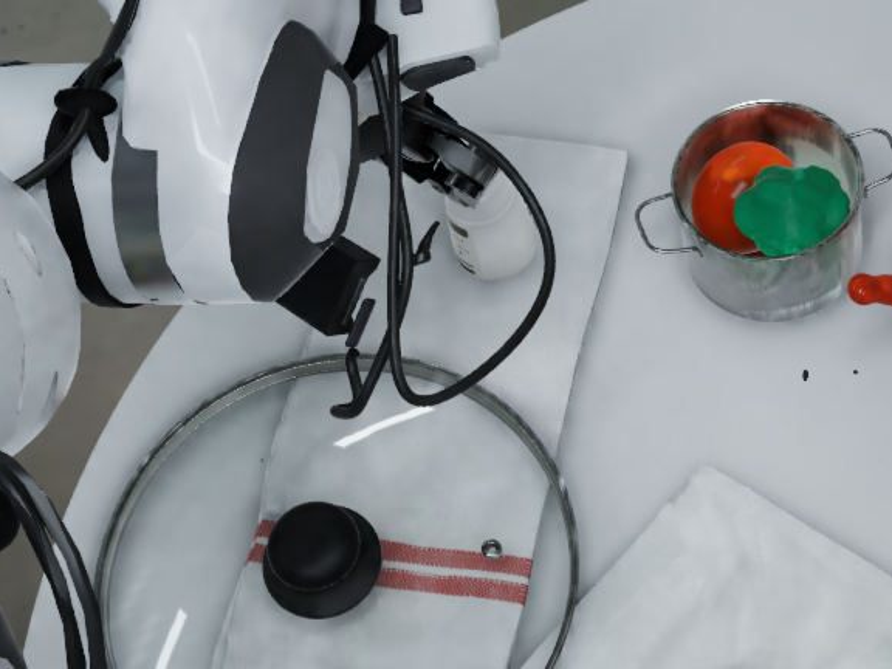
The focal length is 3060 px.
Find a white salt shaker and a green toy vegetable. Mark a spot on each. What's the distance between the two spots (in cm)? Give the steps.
White salt shaker: at (490, 242), depth: about 155.0 cm
Green toy vegetable: at (789, 209), depth: about 148.5 cm
Difference across the image: about 14.2 cm
Depth difference = 155.0 - 148.5 = 6.5 cm
Total distance = sqrt(difference across the image^2 + depth difference^2) = sqrt(14.2^2 + 6.5^2) = 15.6 cm
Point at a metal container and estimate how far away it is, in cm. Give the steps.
Pixel: (789, 126)
Edges: (718, 306), (803, 105)
Span in the image = sqrt((803 - 718)^2 + (306 - 105)^2) = 218 px
True span: about 10.9 cm
Distance from the camera = focal length * true span / span in the image = 3060 * 10.9 / 218 = 153.0 cm
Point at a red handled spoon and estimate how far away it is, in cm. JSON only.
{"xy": [886, 284], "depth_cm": 144.1}
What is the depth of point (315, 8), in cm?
121.0
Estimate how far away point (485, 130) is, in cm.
163.2
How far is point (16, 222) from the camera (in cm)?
97.9
